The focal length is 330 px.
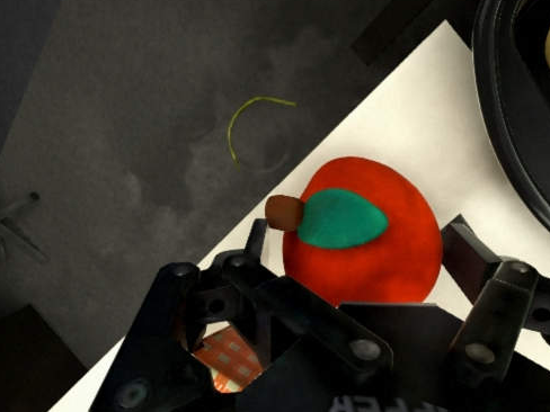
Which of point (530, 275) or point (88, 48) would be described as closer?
point (530, 275)

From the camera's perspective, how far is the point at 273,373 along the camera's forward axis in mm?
77

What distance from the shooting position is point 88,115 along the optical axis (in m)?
1.31

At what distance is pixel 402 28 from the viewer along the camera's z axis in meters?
0.76

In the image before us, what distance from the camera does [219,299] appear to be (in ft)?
0.38

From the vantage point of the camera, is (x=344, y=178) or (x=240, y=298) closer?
(x=240, y=298)

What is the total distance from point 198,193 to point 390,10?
799 mm

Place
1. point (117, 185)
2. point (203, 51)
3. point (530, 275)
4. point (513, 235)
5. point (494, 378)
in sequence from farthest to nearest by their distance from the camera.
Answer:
1. point (117, 185)
2. point (203, 51)
3. point (513, 235)
4. point (530, 275)
5. point (494, 378)

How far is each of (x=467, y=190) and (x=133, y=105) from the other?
4.099ft

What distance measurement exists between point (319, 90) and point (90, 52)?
0.84 m

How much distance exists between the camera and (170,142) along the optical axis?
1194mm

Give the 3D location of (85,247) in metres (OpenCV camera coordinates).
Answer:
(-0.853, 0.190, 1.536)

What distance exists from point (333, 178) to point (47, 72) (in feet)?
5.08

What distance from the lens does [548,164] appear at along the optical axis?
130mm

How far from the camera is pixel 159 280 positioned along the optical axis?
10.6cm

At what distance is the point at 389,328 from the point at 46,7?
5.217 feet

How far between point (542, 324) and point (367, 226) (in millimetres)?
68

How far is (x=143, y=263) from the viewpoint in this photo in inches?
55.89

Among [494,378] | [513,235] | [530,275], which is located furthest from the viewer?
[513,235]

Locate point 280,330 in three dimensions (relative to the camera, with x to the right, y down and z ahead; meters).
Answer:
(0.002, 0.038, 0.099)

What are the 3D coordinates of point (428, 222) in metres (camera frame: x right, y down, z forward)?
(0.065, 0.007, 0.136)

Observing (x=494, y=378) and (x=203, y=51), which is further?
(x=203, y=51)

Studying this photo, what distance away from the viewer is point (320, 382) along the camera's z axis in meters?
0.07
